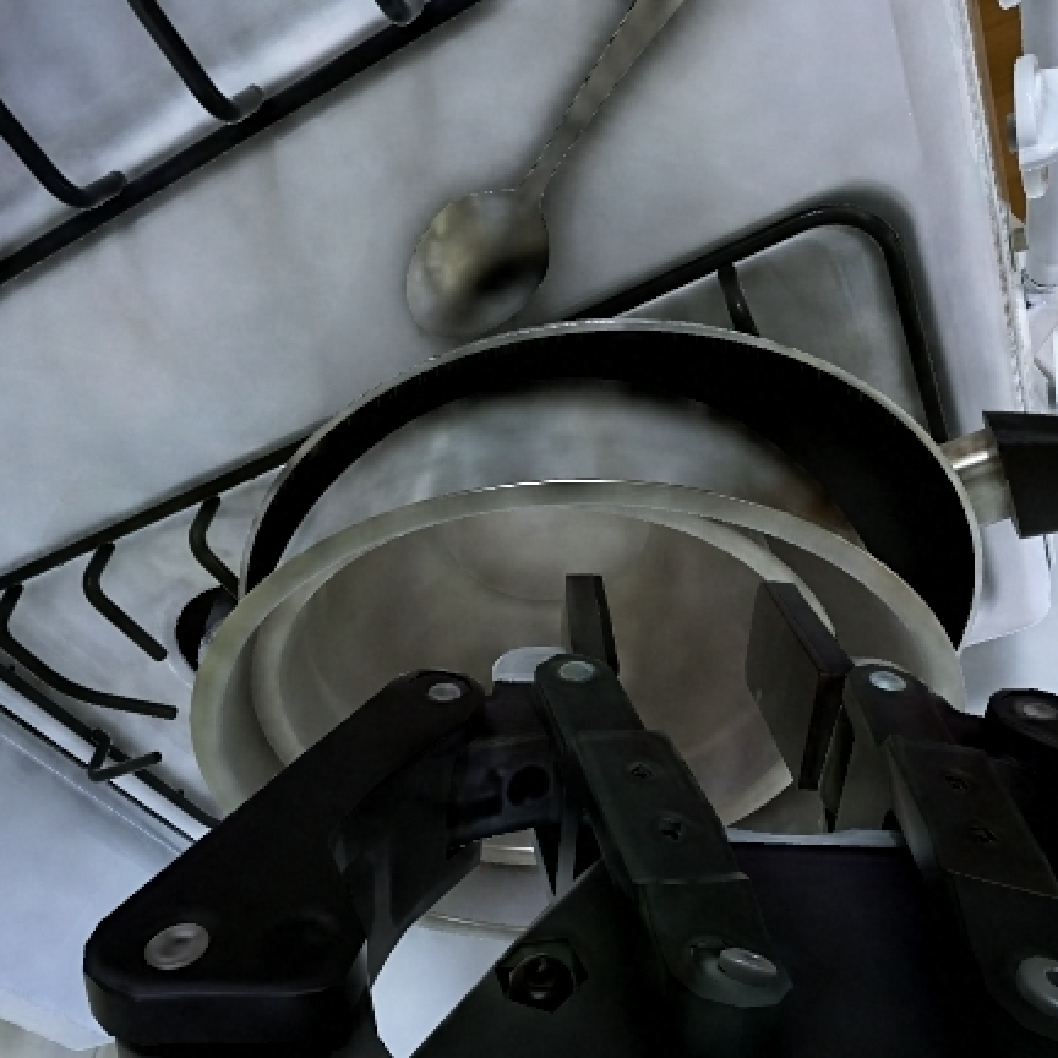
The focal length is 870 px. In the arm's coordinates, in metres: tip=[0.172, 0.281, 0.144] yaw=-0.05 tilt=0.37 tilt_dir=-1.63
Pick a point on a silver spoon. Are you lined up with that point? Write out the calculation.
Silver spoon: pixel (483, 287)
Spot straight below the gripper: (637, 396)
Gap right in the image ≈ -0.046 m
Gap up in the image ≈ -0.003 m
Image right, in the arm's axes = (cos(yaw), sin(yaw)) = (cos(-0.05), sin(-0.05)) = (0.999, -0.050)
Image up, in the arm's axes = (-sin(yaw), cos(yaw)) = (0.050, 0.999)
Move = gap right · image right + gap up · image up = -0.046 · (0.999, -0.050) + (-0.003) · (0.050, 0.999) = (-0.046, -0.001) m
New position = tip + move = (0.172, 0.281) + (-0.046, -0.001) = (0.126, 0.280) m
Distance to move = √((-0.046)² + (-0.001)²) = 0.046 m
Lined up (within 0.02 m)? 0.046 ≥ 0.02, so no
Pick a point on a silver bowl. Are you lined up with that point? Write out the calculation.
Silver bowl: pixel (806, 530)
Spot straight below the gripper: (637, 396)
Gap right in the image ≈ 0.032 m
Gap up in the image ≈ 0.004 m
Image right, in the arm's axes = (cos(yaw), sin(yaw)) = (cos(-0.05), sin(-0.05)) = (0.999, -0.050)
Image up, in the arm's axes = (-sin(yaw), cos(yaw)) = (0.050, 0.999)
Move = gap right · image right + gap up · image up = 0.032 · (0.999, -0.050) + 0.004 · (0.050, 0.999) = (0.032, 0.002) m
New position = tip + move = (0.172, 0.281) + (0.032, 0.002) = (0.204, 0.283) m
Distance to move = √(0.032² + 0.002²) = 0.032 m
Lined up (within 0.02 m)? 0.032 ≥ 0.02, so no
